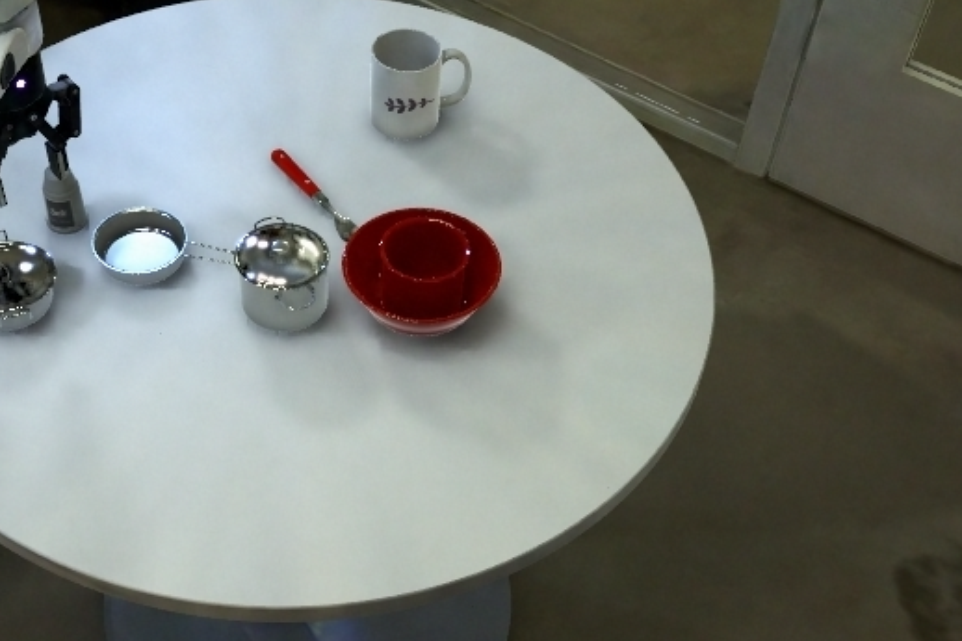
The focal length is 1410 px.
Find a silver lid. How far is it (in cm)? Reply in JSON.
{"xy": [299, 261], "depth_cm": 140.9}
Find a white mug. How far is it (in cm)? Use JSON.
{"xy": [415, 62], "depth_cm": 164.4}
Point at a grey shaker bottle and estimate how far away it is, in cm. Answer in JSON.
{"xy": [60, 209], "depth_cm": 149.6}
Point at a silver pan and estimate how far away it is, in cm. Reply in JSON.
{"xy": [142, 246], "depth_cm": 151.5}
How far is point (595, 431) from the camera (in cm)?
138.6
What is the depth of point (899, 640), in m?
2.107
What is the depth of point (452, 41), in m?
1.757
